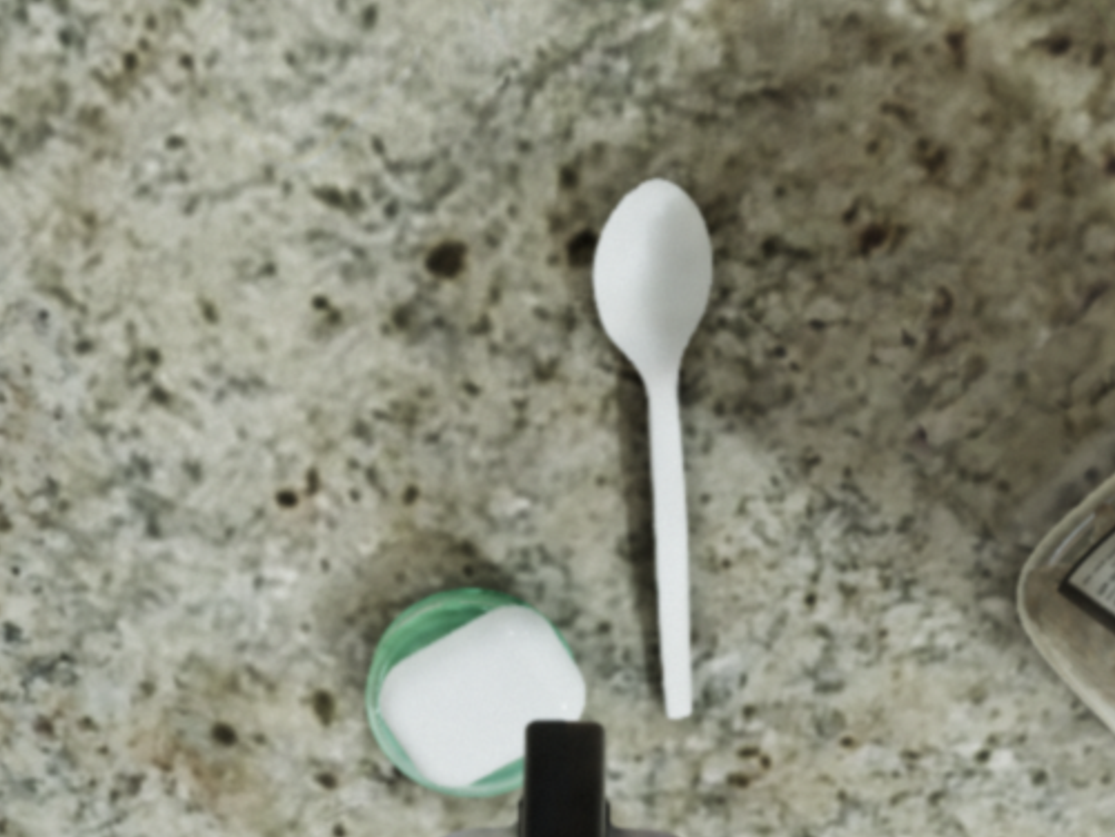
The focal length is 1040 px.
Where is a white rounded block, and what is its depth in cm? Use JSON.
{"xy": [435, 693], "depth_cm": 31.2}
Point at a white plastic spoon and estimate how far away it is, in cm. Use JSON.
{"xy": [642, 270], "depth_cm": 31.2}
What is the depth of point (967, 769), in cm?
35.7
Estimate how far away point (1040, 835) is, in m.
0.363
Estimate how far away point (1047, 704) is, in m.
0.351
